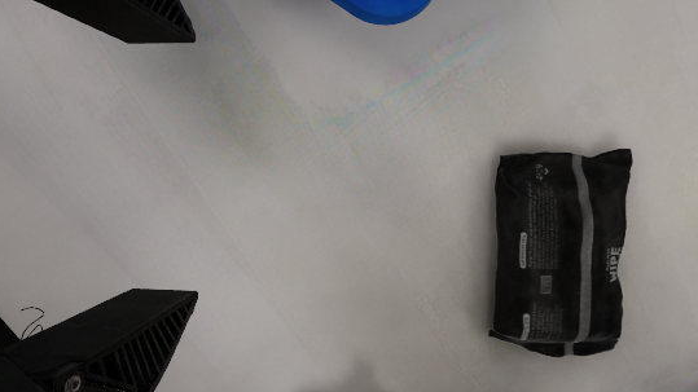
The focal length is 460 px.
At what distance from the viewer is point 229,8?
0.273m

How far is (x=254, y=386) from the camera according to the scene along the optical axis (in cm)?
30.8

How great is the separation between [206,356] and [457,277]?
0.173 m

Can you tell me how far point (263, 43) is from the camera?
278 mm

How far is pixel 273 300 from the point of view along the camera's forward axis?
301 mm

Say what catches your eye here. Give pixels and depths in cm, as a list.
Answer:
- black packet (566, 247): 28.2 cm

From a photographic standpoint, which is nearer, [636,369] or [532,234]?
[532,234]

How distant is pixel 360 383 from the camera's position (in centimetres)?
31.7

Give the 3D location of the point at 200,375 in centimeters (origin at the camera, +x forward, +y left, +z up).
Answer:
(30.3, 9.6, -11.7)

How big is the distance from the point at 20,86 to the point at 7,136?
30 millimetres

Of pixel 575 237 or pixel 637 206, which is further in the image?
pixel 637 206

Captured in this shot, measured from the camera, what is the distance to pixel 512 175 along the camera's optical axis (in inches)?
11.48

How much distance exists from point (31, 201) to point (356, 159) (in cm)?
19.2

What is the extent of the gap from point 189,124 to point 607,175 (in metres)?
0.263

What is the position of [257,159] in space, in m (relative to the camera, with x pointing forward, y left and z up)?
(0.287, 0.056, 0.022)

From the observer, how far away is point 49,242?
281mm

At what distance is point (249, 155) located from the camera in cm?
28.6
